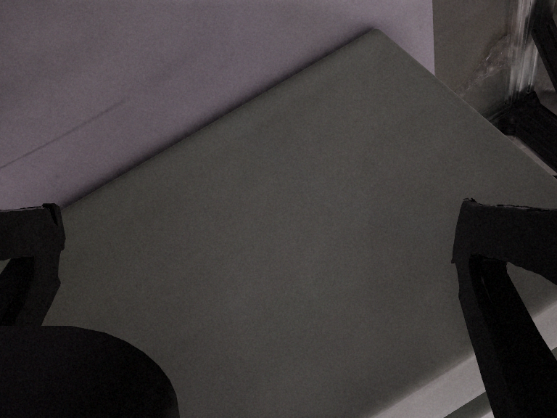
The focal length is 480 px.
the point at (33,156) distance to camera = 20.7 cm.
the point at (434,119) depth value = 19.1 cm.
the point at (415,8) z-depth = 23.7 cm.
farther one between the point at (86,231) and the point at (398,218) = The point at (86,231).
